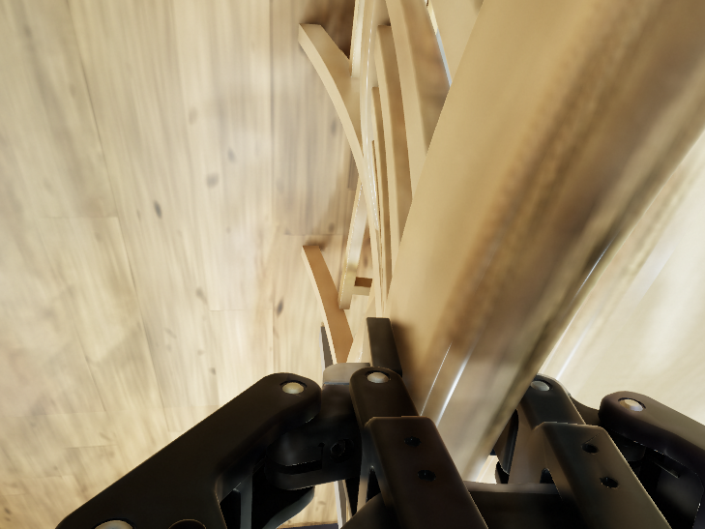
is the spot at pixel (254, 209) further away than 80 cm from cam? yep
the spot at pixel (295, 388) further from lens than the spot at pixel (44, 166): nope
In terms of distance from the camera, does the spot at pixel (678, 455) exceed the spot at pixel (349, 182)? nope
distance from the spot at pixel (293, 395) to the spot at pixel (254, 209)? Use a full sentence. From the spot at pixel (293, 395) to the spot at pixel (254, 209) it is 107.1 cm.
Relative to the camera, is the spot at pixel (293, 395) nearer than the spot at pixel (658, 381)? yep
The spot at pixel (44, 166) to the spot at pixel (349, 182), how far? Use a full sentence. A string stretched from the spot at pixel (44, 166) to the spot at pixel (349, 182) would measure 56.6 cm.
